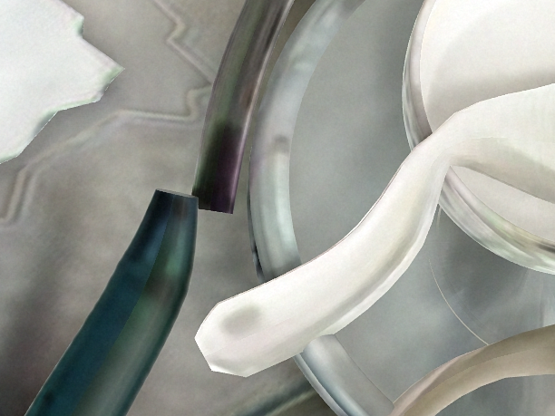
**Question:** What's the camera depth reading for the spot at pixel (7, 54), in millimeters? Say it as you would aloud.
**Answer:** Five hundred four millimetres.

**Question:** What's the depth to the long dark-handled utensil @ (143, 292), in millimeters? Say it as you would aloud.
**Answer:** Four hundred thirty-three millimetres.

**Question:** Distance of the spot at pixel (76, 401) from camera < 300 millimetres? True or false?
**Answer:** False.

**Question:** I need to know if the spot at pixel (333, 378) is closer than 300 millimetres to the camera. True or false?
**Answer:** False.

**Question:** The spot at pixel (81, 389) — depth, in millimeters? Say it as you would aloud.
**Answer:** Four hundred thirty-one millimetres.

**Question:** How far off is the spot at pixel (189, 372) from whoever took this picture, in millimeters? Say it as you would aloud.
**Answer:** Four hundred seventy-three millimetres.

**Question:** Quick sanity check: the spot at pixel (287, 303) more than 700 millimetres out from the camera? True or false?
**Answer:** False.

